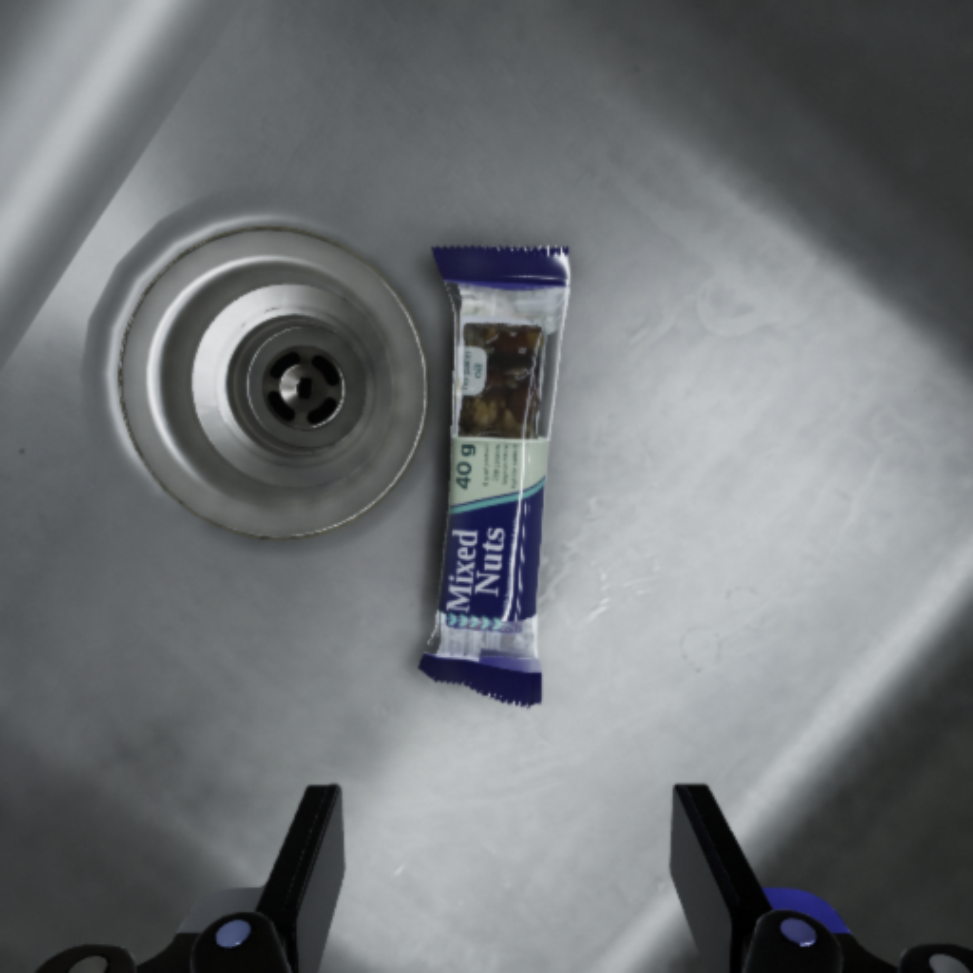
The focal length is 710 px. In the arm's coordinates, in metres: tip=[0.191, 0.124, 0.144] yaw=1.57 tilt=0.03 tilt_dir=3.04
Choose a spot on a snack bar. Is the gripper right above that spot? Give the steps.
Snack bar: at (477, 576)
Where the gripper would land: (498, 644)
Error right in the picture ≈ -0.007 m
Error up in the picture ≈ 0.026 m
Picture right, in the arm's axes = (cos(yaw), sin(yaw)) = (cos(1.57), sin(1.57)) = (0.001, 1.000)
Picture up, in the arm's axes = (-sin(yaw), cos(yaw)) = (-1.000, 0.001)
Move = error right · picture right + error up · picture up = -0.007 · (0.001, 1.000) + 0.026 · (-1.000, 0.001) = (-0.026, -0.007) m
Target = tip + move = (0.191, 0.124) + (-0.026, -0.007) = (0.165, 0.117) m
Distance to move = √((-0.026)² + (-0.007)²) = 0.027 m
Lined up (within 0.02 m)? 0.027 ≥ 0.02, so no
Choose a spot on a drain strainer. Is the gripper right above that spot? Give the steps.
Drain strainer: at (289, 381)
Where the gripper would land: (498, 644)
Error right in the picture ≈ -0.090 m
Error up in the picture ≈ 0.095 m
Picture right, in the arm's axes = (cos(yaw), sin(yaw)) = (cos(1.57), sin(1.57)) = (0.001, 1.000)
Picture up, in the arm's axes = (-sin(yaw), cos(yaw)) = (-1.000, 0.001)
Move = error right · picture right + error up · picture up = -0.090 · (0.001, 1.000) + 0.095 · (-1.000, 0.001) = (-0.095, -0.090) m
Target = tip + move = (0.191, 0.124) + (-0.095, -0.090) = (0.096, 0.034) m
Distance to move = √((-0.095)² + (-0.090)²) = 0.131 m
Lined up (within 0.02 m)? 0.131 ≥ 0.02, so no
